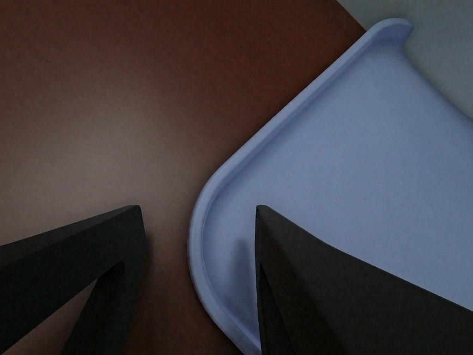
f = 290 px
Pointing the fingers straight at point (159, 137) calls for a shift of 1.8 cm to the left and 1.2 cm up.
Relative to the jaws, the side-to-side position of point (251, 205) is 1.5 cm to the right.
With respect to the fingers, point (352, 170) is located on the right.
